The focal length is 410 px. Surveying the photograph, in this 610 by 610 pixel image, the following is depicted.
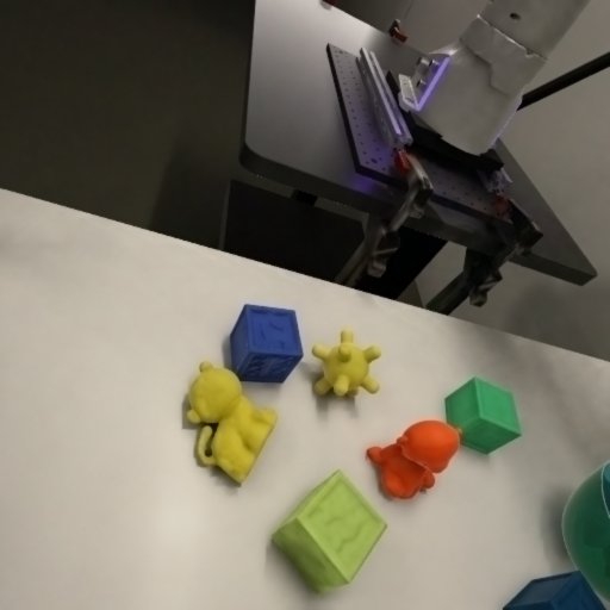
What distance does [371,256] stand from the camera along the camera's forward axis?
0.554 m

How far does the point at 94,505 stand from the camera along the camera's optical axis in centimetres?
28.8

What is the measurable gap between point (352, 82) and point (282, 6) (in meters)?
0.343

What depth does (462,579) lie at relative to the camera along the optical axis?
36.5 cm

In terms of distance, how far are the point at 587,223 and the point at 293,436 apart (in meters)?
1.095

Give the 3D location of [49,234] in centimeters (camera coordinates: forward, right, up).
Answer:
(41.3, -25.8, 7.2)

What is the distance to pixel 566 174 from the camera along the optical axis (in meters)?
1.190

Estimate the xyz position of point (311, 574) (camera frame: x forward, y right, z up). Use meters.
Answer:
(0.303, 0.005, -0.200)

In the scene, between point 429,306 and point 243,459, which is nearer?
point 243,459

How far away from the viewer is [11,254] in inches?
15.03

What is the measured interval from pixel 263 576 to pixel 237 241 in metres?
0.935

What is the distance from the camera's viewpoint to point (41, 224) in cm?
41.6

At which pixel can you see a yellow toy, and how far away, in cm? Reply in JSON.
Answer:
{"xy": [238, 414], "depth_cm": 34.0}

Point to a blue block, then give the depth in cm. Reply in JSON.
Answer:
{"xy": [275, 341], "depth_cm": 37.8}

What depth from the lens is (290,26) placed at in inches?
32.55

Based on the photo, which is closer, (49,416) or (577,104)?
(49,416)

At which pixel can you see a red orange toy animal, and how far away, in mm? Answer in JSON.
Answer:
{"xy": [398, 471], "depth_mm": 382}

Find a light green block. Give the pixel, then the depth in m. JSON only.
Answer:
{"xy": [306, 535], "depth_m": 0.285}

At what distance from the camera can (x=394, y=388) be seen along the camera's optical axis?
1.562 feet

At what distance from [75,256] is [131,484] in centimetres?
23.2

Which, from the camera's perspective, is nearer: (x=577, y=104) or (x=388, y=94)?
(x=388, y=94)
